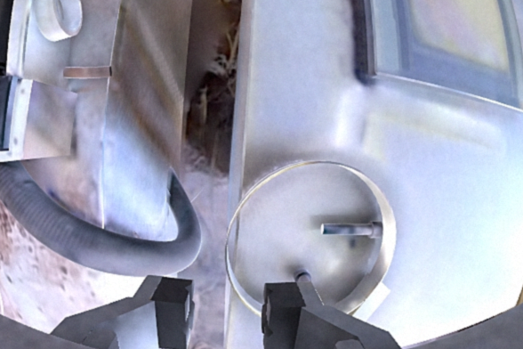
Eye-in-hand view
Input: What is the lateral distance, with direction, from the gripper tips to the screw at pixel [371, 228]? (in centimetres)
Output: My estimate is 6.6 cm right.
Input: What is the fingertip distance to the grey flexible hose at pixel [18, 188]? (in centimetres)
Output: The fingertips are 29.2 cm from the grey flexible hose at pixel [18, 188].
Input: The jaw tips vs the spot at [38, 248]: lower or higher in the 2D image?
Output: In the 2D image, the jaw tips appear lower than the spot at [38, 248].
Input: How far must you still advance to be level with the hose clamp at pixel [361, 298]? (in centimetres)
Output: That'd be 3.1 cm.
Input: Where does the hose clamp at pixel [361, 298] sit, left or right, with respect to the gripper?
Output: Right, that's it.
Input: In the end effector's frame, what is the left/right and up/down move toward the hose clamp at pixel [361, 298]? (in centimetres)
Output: To line the gripper up with the hose clamp at pixel [361, 298] in its own frame, it should move 6.4 cm right and 2.5 cm down.
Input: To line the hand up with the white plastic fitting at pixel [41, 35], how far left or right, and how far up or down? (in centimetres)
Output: Needs 21.2 cm left and 16.8 cm up to point at the white plastic fitting at pixel [41, 35].
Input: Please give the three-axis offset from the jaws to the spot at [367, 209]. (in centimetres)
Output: Go 6.7 cm right, 1.7 cm up and 4.5 cm forward.
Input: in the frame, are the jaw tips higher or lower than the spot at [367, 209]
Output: The jaw tips are lower in the frame.
